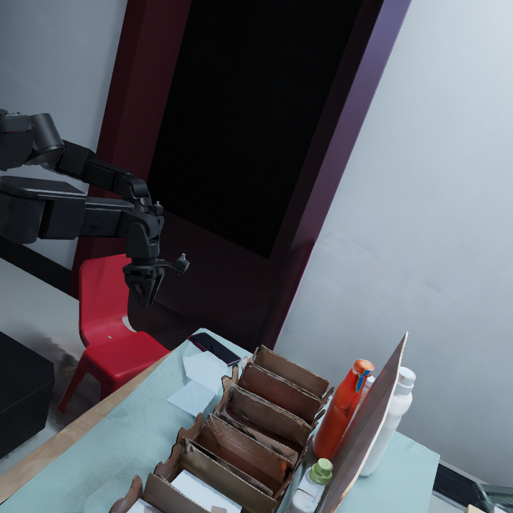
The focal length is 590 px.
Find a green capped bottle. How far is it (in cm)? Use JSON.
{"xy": [299, 506], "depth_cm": 118.5}
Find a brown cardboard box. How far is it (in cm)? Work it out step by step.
Pixel: (303, 383)
Opposite edges: (242, 359), (329, 396)
Size in the image = sqrt((329 - 242)**2 + (396 - 359)**2) = 95 px
Actual size ~ 24.4 cm
Distance = focal length * actual size / size in the image = 590 * 24.4 / 95 = 151.5 cm
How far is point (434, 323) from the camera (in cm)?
222.7
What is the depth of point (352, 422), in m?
1.514
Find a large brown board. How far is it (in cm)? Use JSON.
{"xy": [362, 438], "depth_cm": 118.6}
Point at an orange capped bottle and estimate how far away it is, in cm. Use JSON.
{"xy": [349, 398], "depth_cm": 148.0}
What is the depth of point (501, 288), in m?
2.100
